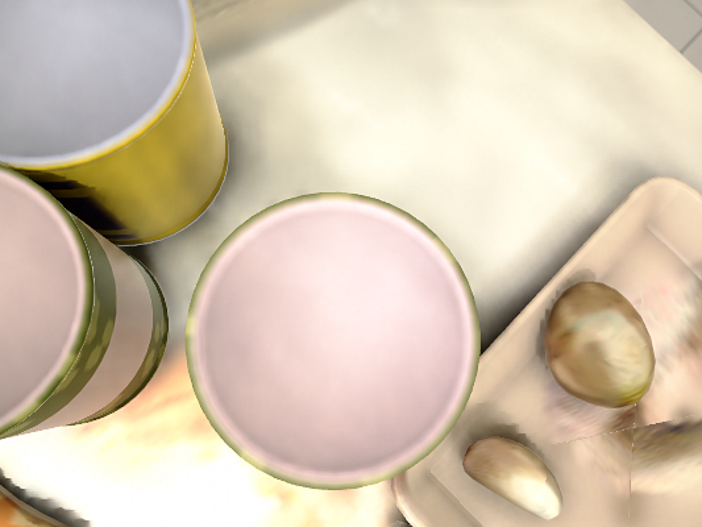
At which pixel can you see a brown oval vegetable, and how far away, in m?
[613,345], 0.190 m

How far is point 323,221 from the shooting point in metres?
0.121

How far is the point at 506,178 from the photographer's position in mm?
236

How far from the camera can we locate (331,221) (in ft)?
0.399

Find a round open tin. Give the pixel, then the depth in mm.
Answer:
(357, 393), 114 mm

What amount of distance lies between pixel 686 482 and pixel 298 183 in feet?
0.653

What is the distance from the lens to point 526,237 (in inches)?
9.11

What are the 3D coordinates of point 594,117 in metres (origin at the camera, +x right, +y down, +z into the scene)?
(0.113, -0.068, 0.247)

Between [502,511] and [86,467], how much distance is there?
155mm

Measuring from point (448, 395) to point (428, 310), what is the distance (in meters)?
0.019

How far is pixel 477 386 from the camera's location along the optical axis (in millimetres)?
201

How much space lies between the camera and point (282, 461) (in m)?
0.109

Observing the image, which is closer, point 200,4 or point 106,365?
point 106,365

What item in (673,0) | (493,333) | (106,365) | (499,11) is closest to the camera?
(106,365)

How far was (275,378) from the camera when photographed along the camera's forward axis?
0.113 m

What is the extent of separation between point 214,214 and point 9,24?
0.094 metres

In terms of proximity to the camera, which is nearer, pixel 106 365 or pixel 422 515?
pixel 106 365

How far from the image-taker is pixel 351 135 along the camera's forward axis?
0.232 meters

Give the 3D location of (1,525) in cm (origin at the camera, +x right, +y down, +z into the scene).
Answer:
(-11.4, 8.6, 17.6)
